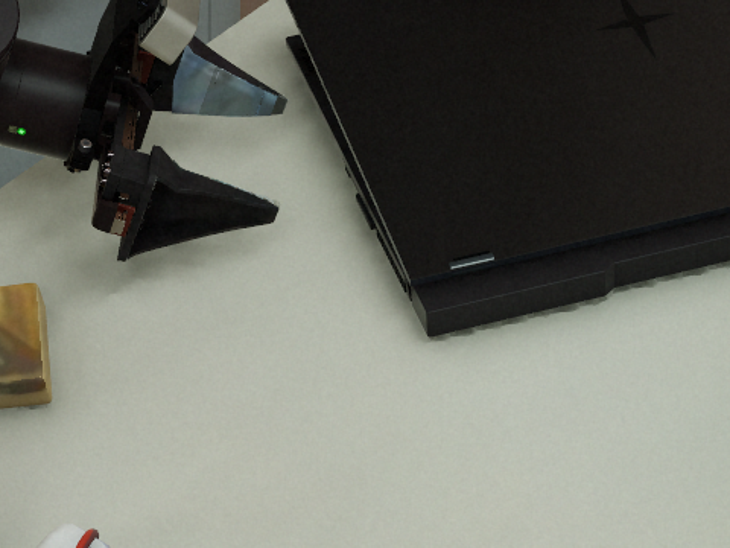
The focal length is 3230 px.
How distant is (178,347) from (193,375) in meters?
0.023

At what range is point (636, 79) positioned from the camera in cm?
175.6

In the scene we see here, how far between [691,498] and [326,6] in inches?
15.51

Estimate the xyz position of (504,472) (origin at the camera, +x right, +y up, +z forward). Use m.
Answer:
(0.068, -0.097, 1.584)

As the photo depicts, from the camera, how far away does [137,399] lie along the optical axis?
163.8 centimetres

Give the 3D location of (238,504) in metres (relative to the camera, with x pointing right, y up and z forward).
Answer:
(-0.062, -0.112, 1.576)

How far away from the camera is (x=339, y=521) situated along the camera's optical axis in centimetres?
156.3

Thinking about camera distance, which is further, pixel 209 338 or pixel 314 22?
pixel 314 22

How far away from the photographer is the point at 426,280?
1658mm

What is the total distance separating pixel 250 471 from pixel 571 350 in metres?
0.181

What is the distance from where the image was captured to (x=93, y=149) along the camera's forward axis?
1669 mm

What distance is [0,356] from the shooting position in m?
1.630

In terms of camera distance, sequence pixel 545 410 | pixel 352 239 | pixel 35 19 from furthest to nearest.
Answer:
pixel 35 19, pixel 352 239, pixel 545 410

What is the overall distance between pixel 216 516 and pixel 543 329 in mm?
209

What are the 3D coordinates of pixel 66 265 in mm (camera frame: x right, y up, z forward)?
(-159, 4, 1722)

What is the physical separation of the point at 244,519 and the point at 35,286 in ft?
0.623

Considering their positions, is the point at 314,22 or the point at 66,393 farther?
the point at 314,22

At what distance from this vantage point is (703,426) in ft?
5.257

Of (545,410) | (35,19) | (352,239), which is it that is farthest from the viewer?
(35,19)

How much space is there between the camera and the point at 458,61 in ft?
5.804

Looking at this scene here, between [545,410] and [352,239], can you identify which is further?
[352,239]

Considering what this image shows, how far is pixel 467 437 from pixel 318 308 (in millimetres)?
127

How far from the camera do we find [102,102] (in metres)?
1.666
